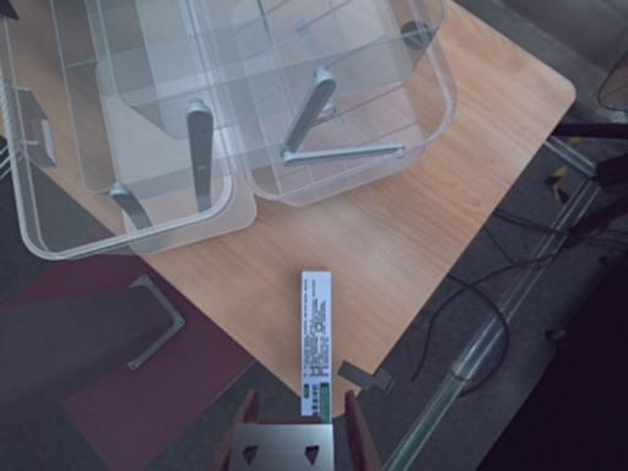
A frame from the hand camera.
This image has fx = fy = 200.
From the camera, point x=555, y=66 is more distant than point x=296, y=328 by 0.697 meters.
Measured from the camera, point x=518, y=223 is 0.877 meters away.
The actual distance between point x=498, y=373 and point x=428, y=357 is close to 0.289 meters.
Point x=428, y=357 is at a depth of 0.845 meters.
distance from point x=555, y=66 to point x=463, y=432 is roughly 1.680 meters
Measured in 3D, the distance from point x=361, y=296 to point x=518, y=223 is 1.018 meters.
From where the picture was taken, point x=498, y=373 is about 0.839 meters away.
